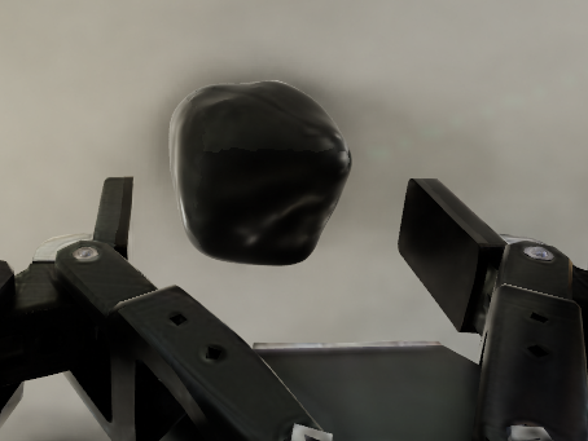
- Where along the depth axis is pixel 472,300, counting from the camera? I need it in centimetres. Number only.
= 14.3
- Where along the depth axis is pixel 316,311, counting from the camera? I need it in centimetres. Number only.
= 26.3
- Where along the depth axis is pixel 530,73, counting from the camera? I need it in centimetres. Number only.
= 23.6
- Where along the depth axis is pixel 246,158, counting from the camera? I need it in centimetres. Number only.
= 17.4
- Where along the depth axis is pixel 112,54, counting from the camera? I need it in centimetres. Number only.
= 19.8
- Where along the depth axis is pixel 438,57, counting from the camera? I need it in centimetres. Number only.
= 22.5
